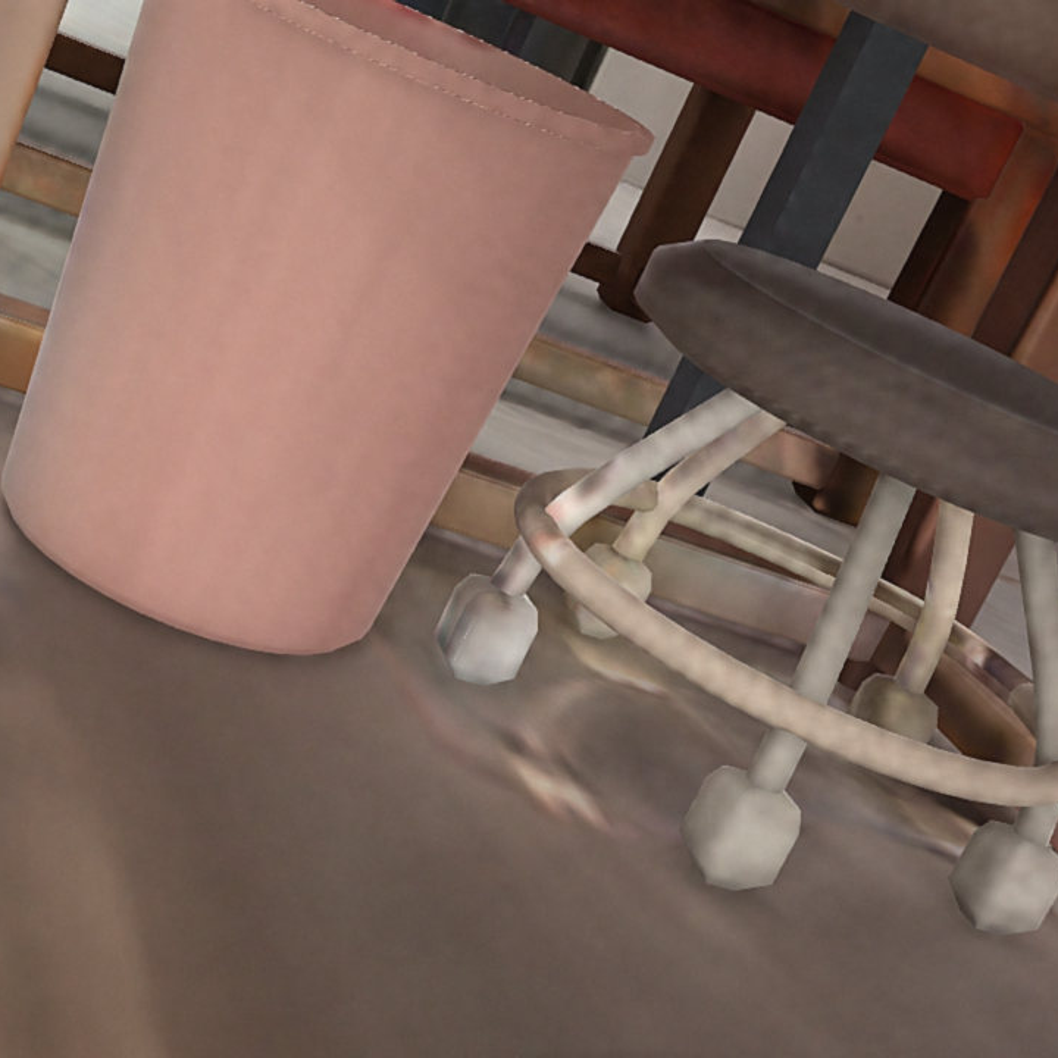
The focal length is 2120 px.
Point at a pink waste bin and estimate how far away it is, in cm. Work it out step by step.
Pixel: (185, 390)
Edge pixels: (80, 210), (489, 415)
Size in the image = sqrt((489 - 80)**2 + (415 - 210)**2) = 457 px
True size ~ 20.8 cm
Depth = focal length * true size / size in the image = 2120 * 20.8 / 457 = 96.5 cm
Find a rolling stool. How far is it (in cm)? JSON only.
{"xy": [836, 388], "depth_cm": 92.1}
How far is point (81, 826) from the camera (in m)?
0.763
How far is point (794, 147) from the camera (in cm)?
142.3
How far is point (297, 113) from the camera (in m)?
0.878
